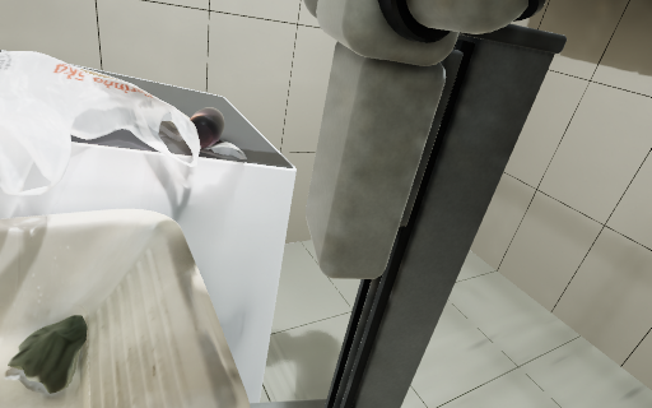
please estimate depth for the dark green cloth near column 51, row 344
Report lengths in cm. Answer in a sentence.
Answer: The depth is 59.2 centimeters.
Which one is less deep in the scene, the white plastic bag near column 93, row 109 or the spot at column 257, row 31? Tell me briefly.
Answer: the white plastic bag near column 93, row 109
What is the distance between the camera and the spot at column 345, row 68, in cm? Tell me briefly.
Answer: Looks like 44.3 centimeters.
need distance the dark green cloth near column 51, row 344 to the white plastic bag near column 93, row 109
Report lengths in cm. Tell me briefly.
Answer: Approximately 37.0 centimeters.
How much extra distance from the camera does the spot at column 381, row 367 have compared with the spot at column 456, row 73, in cm? Answer in a sentence.
Answer: It's 24.8 centimeters deeper.
